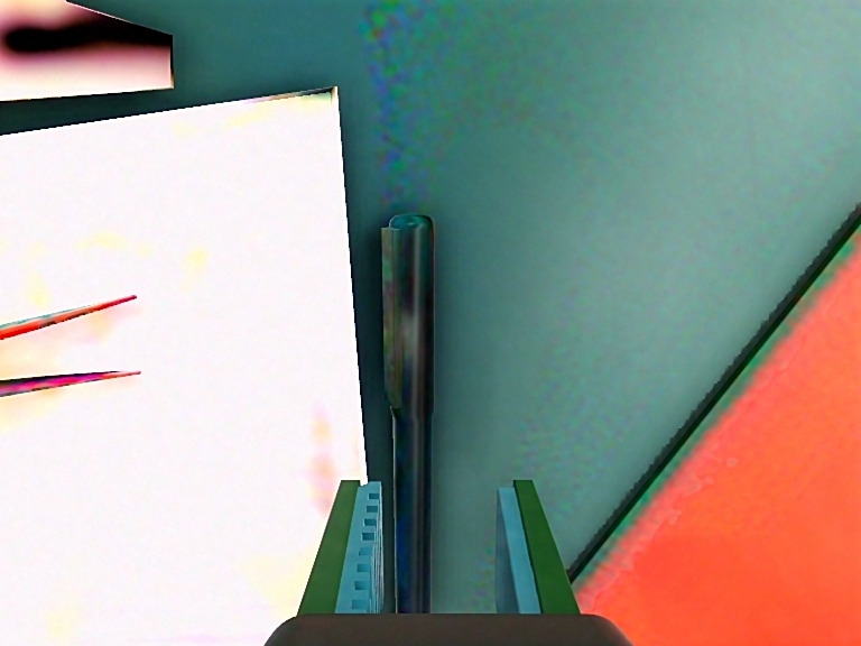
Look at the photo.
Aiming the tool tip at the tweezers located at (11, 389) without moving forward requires 3.2 inches left and 0.9 inches up.
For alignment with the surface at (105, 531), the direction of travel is left.
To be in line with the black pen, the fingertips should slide 0.2 inches left.
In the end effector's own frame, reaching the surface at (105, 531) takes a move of 2.8 inches left, 0.4 inches down and 0.8 inches forward.
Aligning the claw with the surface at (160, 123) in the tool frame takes 2.0 inches left and 2.9 inches up.
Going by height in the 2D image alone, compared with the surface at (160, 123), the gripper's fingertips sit lower.
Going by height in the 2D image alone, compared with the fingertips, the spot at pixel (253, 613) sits lower.
